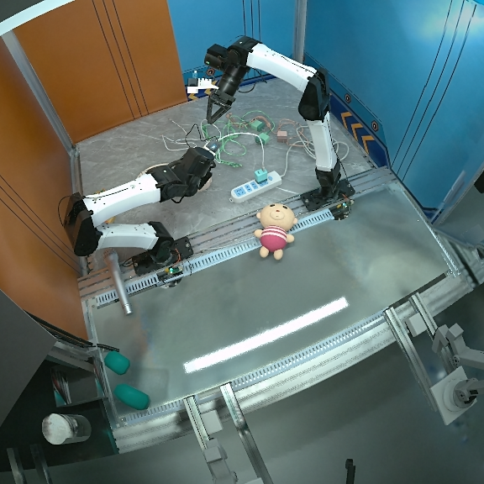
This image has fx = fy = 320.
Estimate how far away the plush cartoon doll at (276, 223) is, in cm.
100.6
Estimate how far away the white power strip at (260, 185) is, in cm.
114.5
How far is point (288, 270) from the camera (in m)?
0.977
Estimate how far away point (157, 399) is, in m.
0.814
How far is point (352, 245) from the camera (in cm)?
100.0
